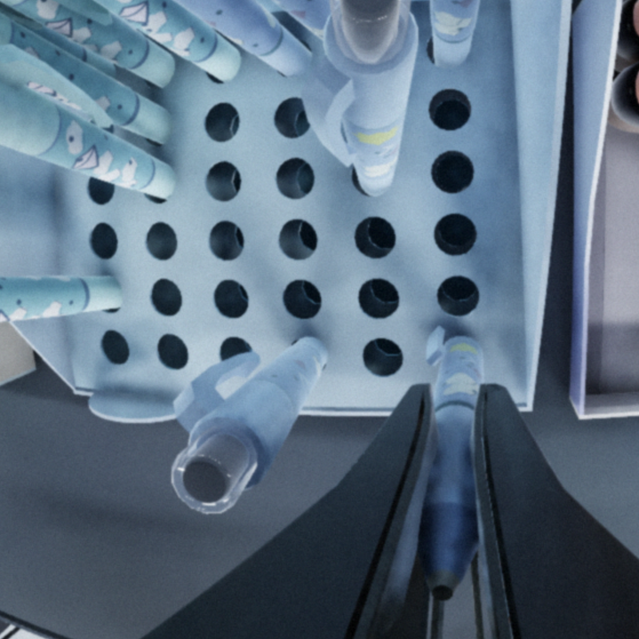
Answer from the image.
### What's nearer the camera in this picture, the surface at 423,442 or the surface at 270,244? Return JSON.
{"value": "surface at 423,442"}

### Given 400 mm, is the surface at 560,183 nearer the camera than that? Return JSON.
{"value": true}

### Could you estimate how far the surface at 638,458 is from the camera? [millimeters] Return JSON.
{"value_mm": 193}

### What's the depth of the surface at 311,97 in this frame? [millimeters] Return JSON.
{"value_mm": 67}

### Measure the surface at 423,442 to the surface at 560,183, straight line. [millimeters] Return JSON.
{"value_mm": 133}

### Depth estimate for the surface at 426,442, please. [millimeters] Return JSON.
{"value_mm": 77}

